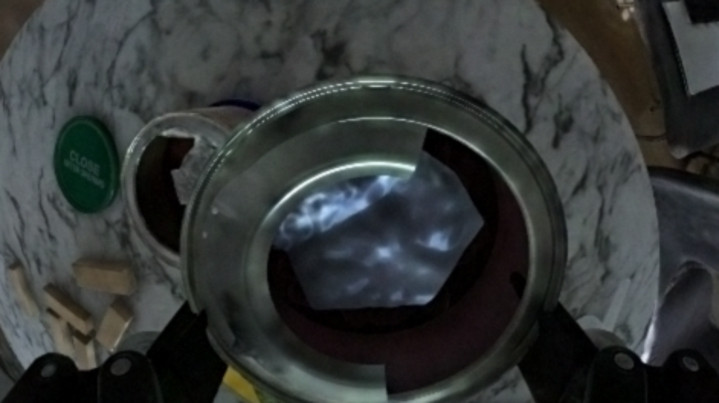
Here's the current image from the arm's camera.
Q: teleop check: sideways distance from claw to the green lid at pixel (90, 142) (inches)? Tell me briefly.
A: Probably 8.7 inches left.
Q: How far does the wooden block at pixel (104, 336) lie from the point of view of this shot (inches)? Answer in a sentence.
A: The wooden block at pixel (104, 336) sits about 10.2 inches away.
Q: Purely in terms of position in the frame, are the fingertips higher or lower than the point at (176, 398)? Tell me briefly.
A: In the frame, the fingertips appear higher than the point at (176, 398).
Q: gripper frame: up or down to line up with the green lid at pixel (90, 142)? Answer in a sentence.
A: For pointing at the green lid at pixel (90, 142), the required vertical shift in gripper coordinates is up.
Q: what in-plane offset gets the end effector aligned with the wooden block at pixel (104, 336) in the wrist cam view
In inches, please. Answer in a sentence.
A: Shift 11.0 inches left and 5.7 inches down.
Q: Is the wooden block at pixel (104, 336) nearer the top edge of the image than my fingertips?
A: No.
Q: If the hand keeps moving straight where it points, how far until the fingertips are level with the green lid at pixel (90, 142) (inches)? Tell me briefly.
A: Around 4.6 inches forward.
